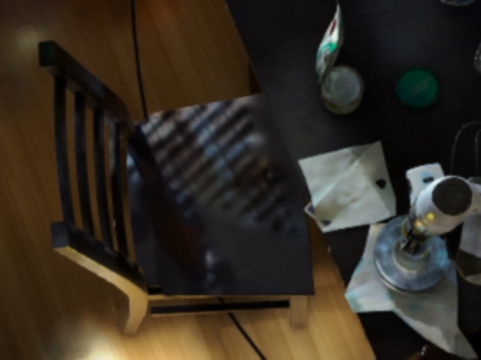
Find the true width of the white napkin near [349, 195]. Report lengths in centimeters. A rough figure will do. Write numbers in words. Answer: sixteen centimetres
Give your best guess for how wide the green round lid near [422, 88] is. Report lengths in centimeters. A rough figure will do. Write numbers in words. Answer: nine centimetres
